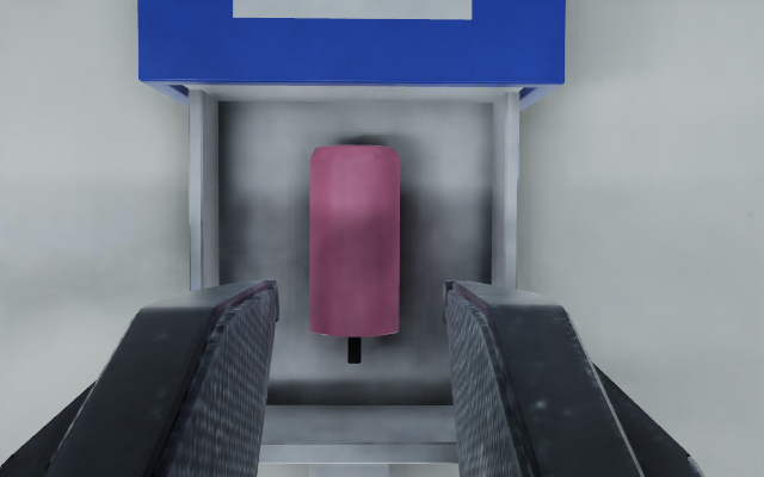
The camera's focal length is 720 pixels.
The end effector points straight at the surface at (312,87) after shifting 0 inches to the left and 1 inch up.
For alignment with the surface at (659,255), the direction of travel is right.
Measured from the fingertips, the surface at (719,193) is 3 inches away.
The surface at (659,255) lies ahead of the gripper tips, along the gripper axis, by 1 inch.
